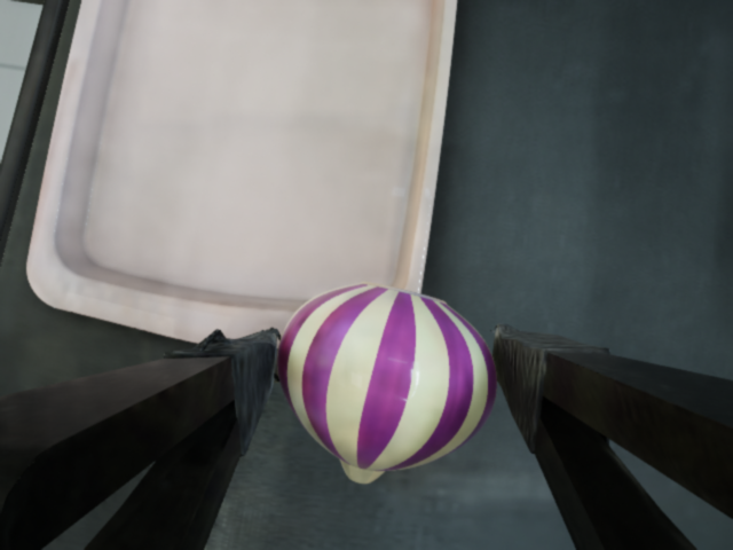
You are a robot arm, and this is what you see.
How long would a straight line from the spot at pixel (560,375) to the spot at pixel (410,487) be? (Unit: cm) That's roughly 10.8 cm.
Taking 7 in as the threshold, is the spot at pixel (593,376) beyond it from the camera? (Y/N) N.
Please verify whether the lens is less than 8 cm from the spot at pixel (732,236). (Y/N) N.
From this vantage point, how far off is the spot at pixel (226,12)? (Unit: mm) Somewhere near 191 mm.
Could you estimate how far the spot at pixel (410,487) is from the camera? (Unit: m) Around 0.169 m.
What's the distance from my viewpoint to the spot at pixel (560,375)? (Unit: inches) It's 3.2 in away.
